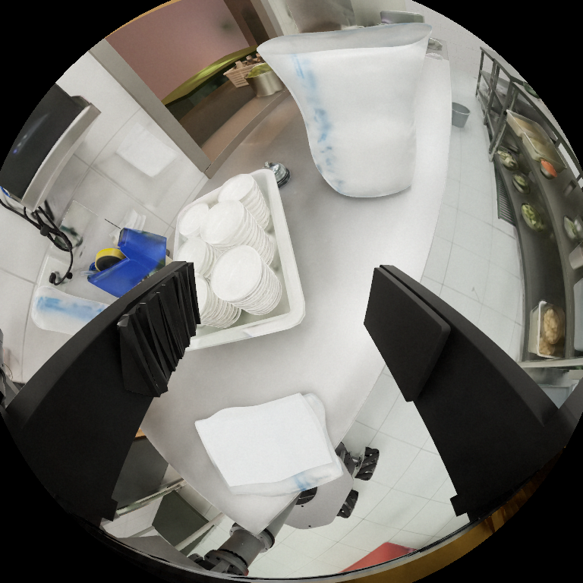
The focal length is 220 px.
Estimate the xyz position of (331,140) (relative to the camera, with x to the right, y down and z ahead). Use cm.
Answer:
(6.4, -24.4, 28.7)

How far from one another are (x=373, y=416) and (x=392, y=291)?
1202 millimetres

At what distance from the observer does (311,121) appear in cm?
27.0

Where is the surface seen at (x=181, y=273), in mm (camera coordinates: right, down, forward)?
(-39, -6, 71)

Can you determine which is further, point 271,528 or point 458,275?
point 458,275

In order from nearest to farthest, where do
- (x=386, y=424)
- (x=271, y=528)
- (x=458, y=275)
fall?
(x=271, y=528) < (x=386, y=424) < (x=458, y=275)

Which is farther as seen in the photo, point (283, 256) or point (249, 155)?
point (249, 155)

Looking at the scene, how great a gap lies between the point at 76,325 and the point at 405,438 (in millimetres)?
1437

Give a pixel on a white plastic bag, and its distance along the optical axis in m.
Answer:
(236, 431), 0.332 m

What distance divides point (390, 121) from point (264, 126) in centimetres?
55.8

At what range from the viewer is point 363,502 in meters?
0.804

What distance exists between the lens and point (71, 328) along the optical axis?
0.301 m

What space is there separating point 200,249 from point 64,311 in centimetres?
35.3

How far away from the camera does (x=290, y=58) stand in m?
0.176

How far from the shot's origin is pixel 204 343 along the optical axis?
0.999 feet

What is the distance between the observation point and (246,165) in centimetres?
55.2

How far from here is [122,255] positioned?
35.9 cm

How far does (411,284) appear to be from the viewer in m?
0.064
